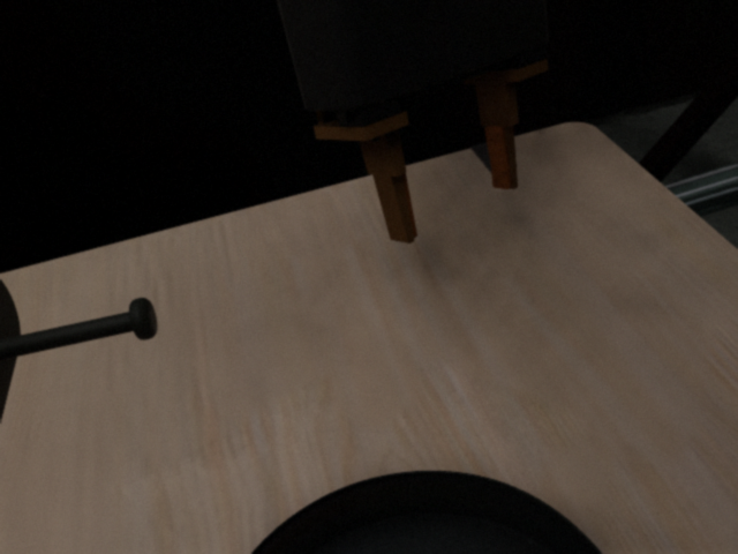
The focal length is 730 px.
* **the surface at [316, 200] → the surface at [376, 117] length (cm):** 22.0
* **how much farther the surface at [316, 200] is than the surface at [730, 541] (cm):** 24.0
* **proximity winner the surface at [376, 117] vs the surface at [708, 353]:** surface at [376, 117]
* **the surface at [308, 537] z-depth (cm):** 30.6
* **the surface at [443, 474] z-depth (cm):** 30.1
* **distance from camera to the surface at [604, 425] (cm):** 34.4
